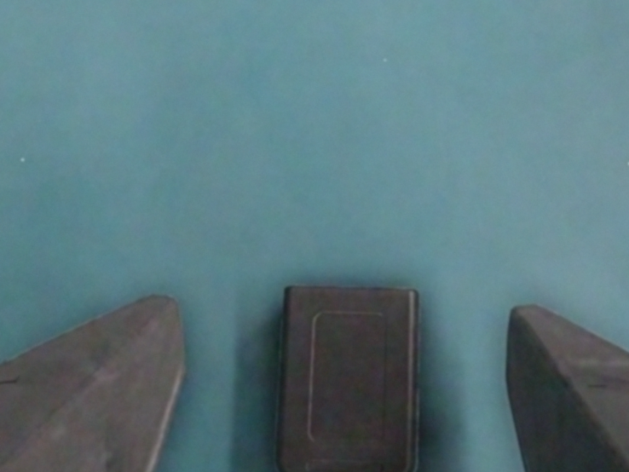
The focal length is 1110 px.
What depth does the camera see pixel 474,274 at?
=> Depth: 0.146 metres.
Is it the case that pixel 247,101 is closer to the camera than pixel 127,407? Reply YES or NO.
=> NO.
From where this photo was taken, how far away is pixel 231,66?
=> Depth: 0.156 metres.
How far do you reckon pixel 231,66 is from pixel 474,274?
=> Around 0.045 metres.
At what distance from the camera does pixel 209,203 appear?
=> 0.151 metres from the camera.
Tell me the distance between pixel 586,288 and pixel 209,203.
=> Looks like 0.052 metres.
